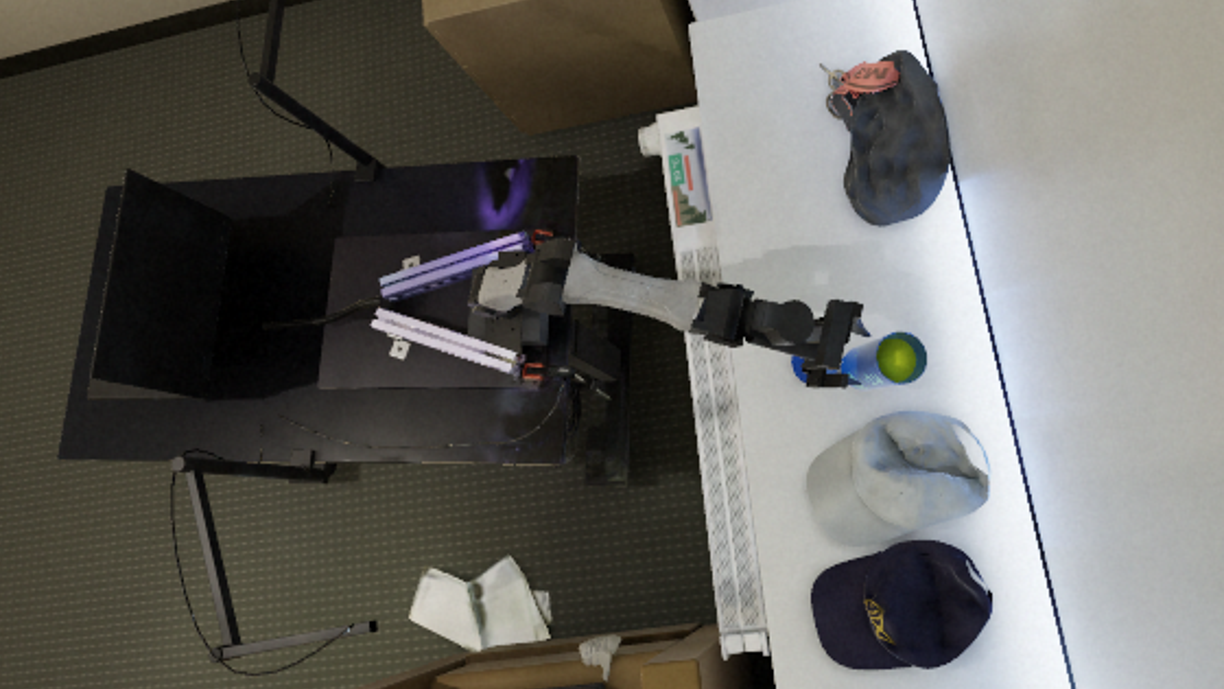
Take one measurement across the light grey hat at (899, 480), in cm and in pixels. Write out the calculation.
True size ~ 17.9 cm
Edges: (879, 415), (914, 528)
Apparent size = sqrt((914 - 879)**2 + (528 - 415)**2) = 118 px
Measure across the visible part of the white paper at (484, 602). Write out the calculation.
True size ~ 37.2 cm
Edges: (408, 615), (548, 593)
Apparent size = sqrt((548 - 408)**2 + (615 - 593)**2) = 142 px
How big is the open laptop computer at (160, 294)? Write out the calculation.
True size ~ 40.3 cm
Edges: (146, 399), (176, 190)
Apparent size = sqrt((176 - 146)**2 + (399 - 190)**2) = 211 px
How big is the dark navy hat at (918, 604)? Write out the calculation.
True size ~ 26.8 cm
Edges: (810, 604), (992, 604)
Apparent size = 992 - 810 = 182 px
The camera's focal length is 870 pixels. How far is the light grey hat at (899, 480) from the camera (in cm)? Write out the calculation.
Distance from the camera = focal length * true size / apparent size = 870 * 17.9 / 118 = 132.0 cm
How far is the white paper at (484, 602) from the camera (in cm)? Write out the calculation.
Distance from the camera = focal length * true size / apparent size = 870 * 37.2 / 142 = 227.9 cm
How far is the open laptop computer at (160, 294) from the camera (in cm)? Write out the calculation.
Distance from the camera = focal length * true size / apparent size = 870 * 40.3 / 211 = 166.2 cm
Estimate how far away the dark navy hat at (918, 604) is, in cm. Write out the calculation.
Distance from the camera = focal length * true size / apparent size = 870 * 26.8 / 182 = 128.1 cm
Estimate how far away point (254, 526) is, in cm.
247.9
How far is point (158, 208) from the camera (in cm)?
153.4
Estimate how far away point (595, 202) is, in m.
2.483
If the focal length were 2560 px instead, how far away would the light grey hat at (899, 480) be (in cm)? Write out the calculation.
Distance from the camera = focal length * true size / apparent size = 2560 * 17.9 / 118 = 388.3 cm
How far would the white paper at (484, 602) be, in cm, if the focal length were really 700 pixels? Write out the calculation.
Distance from the camera = focal length * true size / apparent size = 700 * 37.2 / 142 = 183.4 cm
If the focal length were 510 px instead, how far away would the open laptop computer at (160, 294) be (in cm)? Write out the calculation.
Distance from the camera = focal length * true size / apparent size = 510 * 40.3 / 211 = 97.4 cm
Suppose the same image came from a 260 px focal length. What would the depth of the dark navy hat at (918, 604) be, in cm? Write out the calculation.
Distance from the camera = focal length * true size / apparent size = 260 * 26.8 / 182 = 38.3 cm
